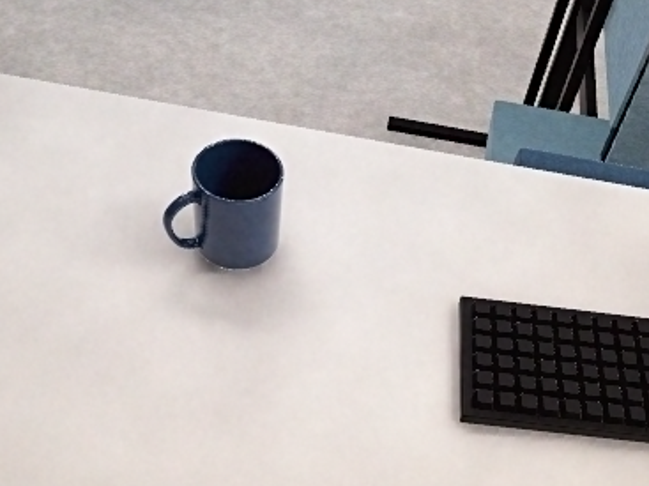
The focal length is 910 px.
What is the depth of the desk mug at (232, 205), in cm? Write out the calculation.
Actual size ≈ 11.7 cm
Edge pixels: (206, 259), (263, 145)
Size in pixels = √((263 − 206)² + (259 − 145)²) = 127 px
Distance = focal length × actual size / size in pixels = 910 × 11.7 / 127 = 83.8 cm
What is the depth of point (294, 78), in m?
2.13
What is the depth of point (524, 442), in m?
0.77
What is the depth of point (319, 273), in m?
0.85
